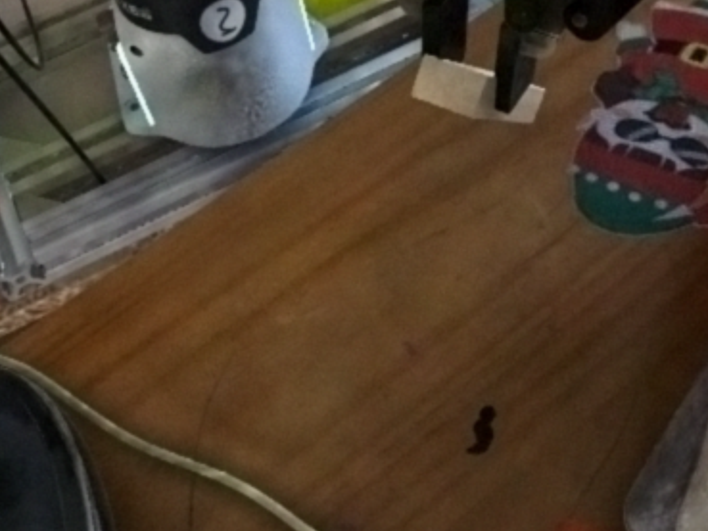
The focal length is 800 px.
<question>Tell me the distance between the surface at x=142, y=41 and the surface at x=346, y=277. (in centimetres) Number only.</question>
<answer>32.9</answer>
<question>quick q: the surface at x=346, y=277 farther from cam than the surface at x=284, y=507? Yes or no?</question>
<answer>yes</answer>
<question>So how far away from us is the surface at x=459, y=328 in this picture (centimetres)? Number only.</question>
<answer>32.6</answer>
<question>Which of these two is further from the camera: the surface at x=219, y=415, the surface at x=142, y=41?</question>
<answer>surface at x=142, y=41</answer>
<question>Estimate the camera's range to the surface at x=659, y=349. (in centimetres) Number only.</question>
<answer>31.2</answer>
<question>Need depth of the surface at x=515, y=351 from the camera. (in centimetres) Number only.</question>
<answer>31.8</answer>
